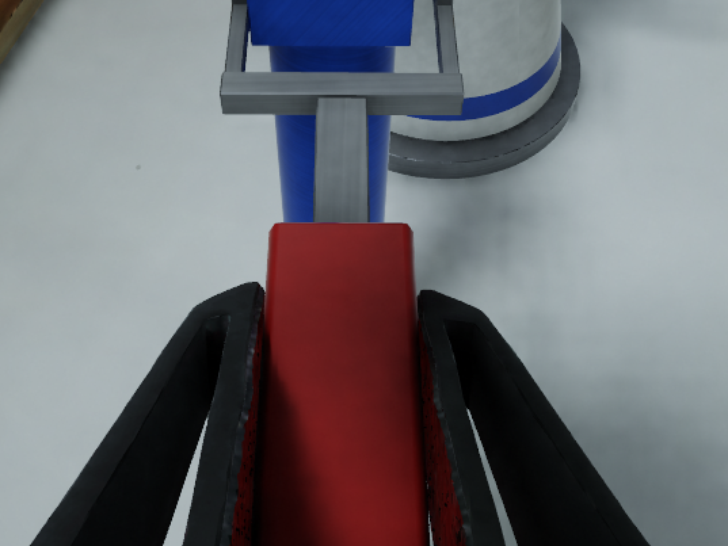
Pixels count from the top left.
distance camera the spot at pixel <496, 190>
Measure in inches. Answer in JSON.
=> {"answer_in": 14.1}
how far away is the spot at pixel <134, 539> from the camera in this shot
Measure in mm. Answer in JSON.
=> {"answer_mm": 84}
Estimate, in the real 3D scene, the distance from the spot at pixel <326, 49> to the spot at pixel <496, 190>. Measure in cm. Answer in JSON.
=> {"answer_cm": 20.1}
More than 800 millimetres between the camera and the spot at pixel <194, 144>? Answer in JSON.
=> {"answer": false}
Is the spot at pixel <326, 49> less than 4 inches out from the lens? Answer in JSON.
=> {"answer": false}
